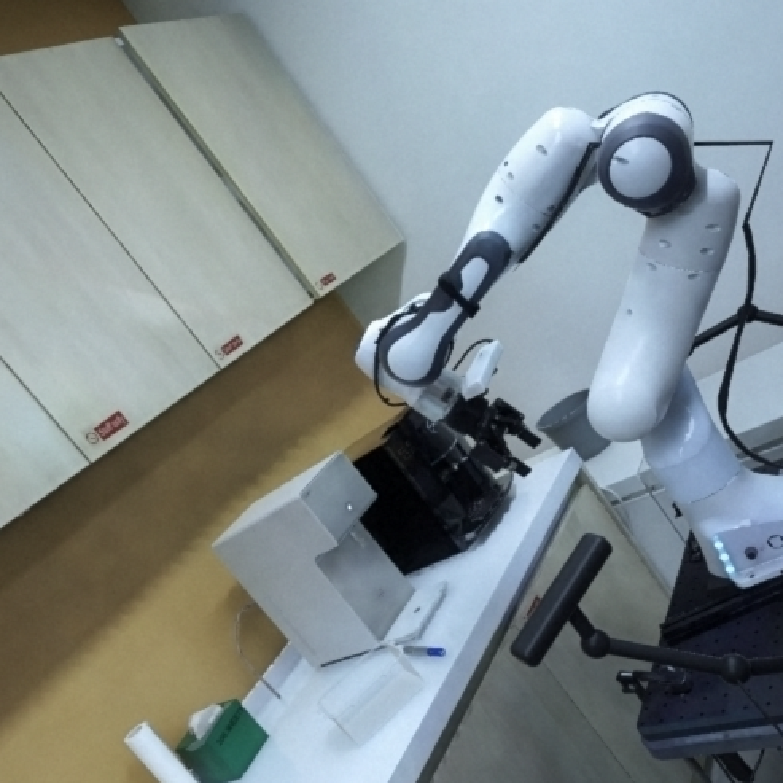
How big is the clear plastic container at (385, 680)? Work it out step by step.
Physical size ≈ 16.5 cm
Edges: (337, 723), (405, 658)
Size in pixels = √((405 − 337)² + (723 − 658)²) = 94 px
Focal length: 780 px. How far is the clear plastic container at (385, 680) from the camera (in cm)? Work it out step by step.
Distance = focal length × physical size ÷ size in pixels = 780 × 16.5 ÷ 94 = 136.9 cm
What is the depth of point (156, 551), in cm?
179.7
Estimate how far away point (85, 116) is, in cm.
168.4
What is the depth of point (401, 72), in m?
2.088
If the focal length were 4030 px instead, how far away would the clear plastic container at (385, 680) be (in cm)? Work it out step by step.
Distance = focal length × physical size ÷ size in pixels = 4030 × 16.5 ÷ 94 = 707.4 cm
